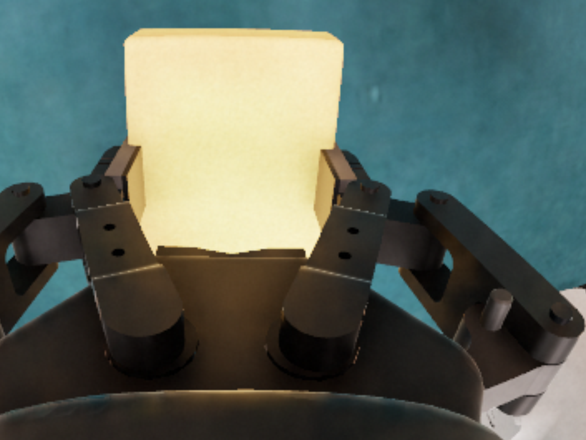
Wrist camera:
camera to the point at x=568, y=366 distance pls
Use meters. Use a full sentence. Relative to the camera, the point at x=568, y=366 sits at a depth of 0.322 m.
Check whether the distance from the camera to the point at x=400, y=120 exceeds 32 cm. no
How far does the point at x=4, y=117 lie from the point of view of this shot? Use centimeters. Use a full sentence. The point at x=4, y=117 lies at roughly 21.9 cm from the camera.
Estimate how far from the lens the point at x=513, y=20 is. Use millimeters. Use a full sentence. The point at x=513, y=20 has a depth from the camera of 231 mm.
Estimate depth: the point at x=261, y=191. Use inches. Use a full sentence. Measured from the camera, the point at x=261, y=191 is 5.8 in away.
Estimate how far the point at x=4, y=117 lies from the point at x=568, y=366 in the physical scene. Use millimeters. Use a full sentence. The distance from the point at x=568, y=366 to the point at x=4, y=117 is 460 mm.
